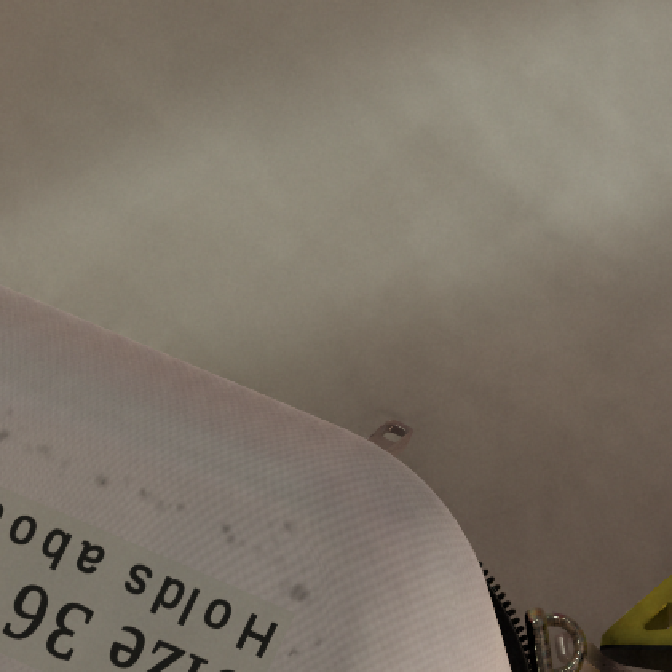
**Question:** Between point (x=320, y=176) and point (x=498, y=316), how far is it (mm)?
**Answer:** About 52 mm.

**Question:** Based on this photo, what's the distance between point (x=286, y=278) and point (x=463, y=387) (mm)?
**Answer:** About 47 mm.

**Question:** What's the camera's distance to point (x=237, y=5) (mm)?
**Answer:** About 1072 mm.

**Question:** What's the camera depth reading for point (x=286, y=278) (mm)?
**Answer:** About 1050 mm.

**Question:** What depth would a depth sensor at the camera report for point (x=463, y=387) (mm)?
**Answer:** About 1040 mm.

**Question:** Can you tell how far point (x=498, y=316) is from the camera (mm)?
**Answer:** About 1044 mm.

**Question:** Looking at this photo, what's the depth of point (x=549, y=110) (mm)?
**Answer:** About 1059 mm.

**Question:** From the camera, how far is point (x=32, y=71) (mm)?
**Answer:** About 1070 mm.

